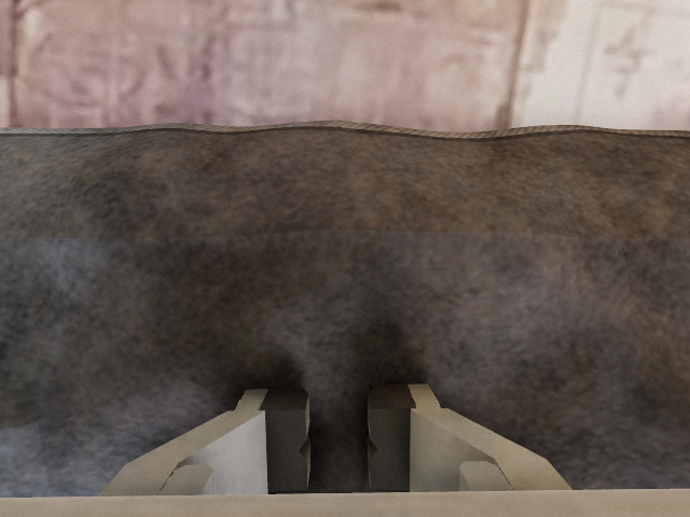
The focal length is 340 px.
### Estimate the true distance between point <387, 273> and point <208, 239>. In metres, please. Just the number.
0.040

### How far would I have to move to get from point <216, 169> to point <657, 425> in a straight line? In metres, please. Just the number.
0.113

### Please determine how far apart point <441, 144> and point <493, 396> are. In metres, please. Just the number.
0.064

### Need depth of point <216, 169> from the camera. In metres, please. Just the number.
0.081

